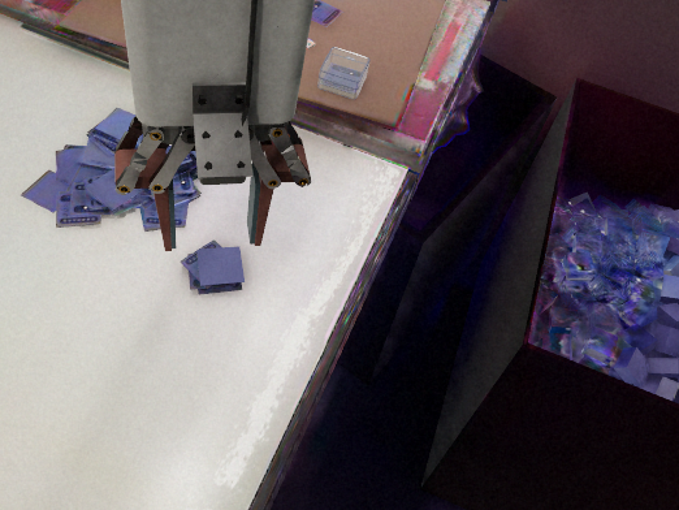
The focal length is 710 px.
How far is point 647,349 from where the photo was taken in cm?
95.8

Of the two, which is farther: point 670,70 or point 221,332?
point 670,70

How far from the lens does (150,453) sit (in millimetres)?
438

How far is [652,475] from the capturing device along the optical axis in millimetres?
922

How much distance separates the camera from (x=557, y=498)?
106.6 centimetres

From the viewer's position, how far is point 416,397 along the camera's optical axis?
4.371 feet

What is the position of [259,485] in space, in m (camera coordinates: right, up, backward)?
(-0.049, -0.143, -0.436)

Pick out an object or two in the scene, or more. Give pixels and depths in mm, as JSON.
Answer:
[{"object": "clear plastic box", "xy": [334, 68], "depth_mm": 618}]

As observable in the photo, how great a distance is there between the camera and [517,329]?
884 mm

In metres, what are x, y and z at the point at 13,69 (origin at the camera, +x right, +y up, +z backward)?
(-0.287, 0.163, -0.621)

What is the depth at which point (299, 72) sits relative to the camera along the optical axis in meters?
0.35

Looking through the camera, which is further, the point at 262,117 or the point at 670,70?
the point at 670,70

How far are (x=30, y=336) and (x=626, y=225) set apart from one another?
0.91m

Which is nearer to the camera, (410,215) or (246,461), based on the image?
(246,461)

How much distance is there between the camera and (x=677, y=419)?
81.7 cm

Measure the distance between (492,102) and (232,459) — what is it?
3.237 feet

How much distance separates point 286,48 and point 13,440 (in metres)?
0.29

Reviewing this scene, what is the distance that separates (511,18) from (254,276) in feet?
5.99
